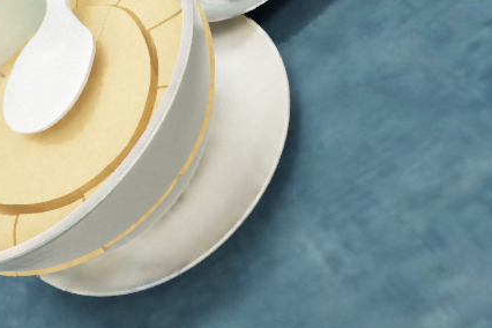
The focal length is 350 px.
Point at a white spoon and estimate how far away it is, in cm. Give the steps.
Pixel: (42, 66)
Opposite edges: (23, 133), (76, 16)
Size in pixels = √((76 − 23)² + (133 − 16)²) = 128 px
True size ≈ 4.5 cm
Depth = focal length × true size / size in pixels = 350 × 4.5 / 128 = 12.3 cm
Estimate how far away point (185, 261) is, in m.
0.119
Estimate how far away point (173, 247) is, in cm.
12.9
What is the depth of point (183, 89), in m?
0.085
